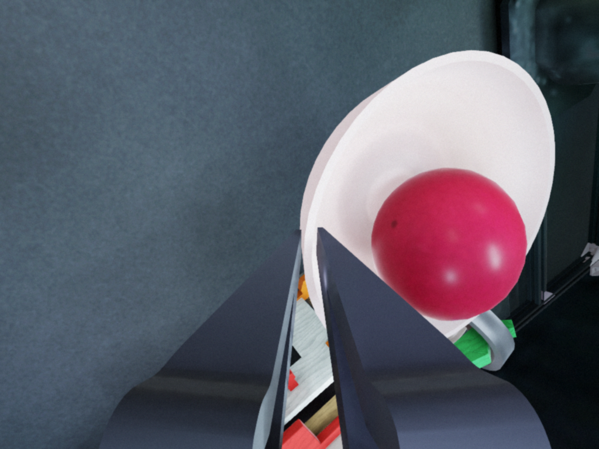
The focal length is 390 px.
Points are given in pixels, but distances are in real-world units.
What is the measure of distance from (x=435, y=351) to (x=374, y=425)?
1.7 centimetres

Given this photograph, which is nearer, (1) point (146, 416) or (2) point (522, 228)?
(1) point (146, 416)

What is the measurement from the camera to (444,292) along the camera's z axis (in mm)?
115

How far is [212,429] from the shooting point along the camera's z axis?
0.164 ft

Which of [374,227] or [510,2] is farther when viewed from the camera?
[510,2]

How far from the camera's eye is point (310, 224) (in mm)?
103

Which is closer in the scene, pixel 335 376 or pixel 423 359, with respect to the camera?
pixel 423 359

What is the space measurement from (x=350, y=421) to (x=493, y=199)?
0.246ft

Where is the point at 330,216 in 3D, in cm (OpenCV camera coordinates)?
(1.1, -0.3, 13.9)

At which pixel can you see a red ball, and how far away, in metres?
(420,230), 0.115 metres

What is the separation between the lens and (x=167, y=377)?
6.3cm

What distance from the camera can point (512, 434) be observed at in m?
0.050

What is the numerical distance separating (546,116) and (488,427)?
0.371 feet

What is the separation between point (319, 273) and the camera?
0.363 ft

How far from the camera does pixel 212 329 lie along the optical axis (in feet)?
0.243

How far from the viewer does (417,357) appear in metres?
0.068

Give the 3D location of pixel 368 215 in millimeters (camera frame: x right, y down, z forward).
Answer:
(26, -3, 146)
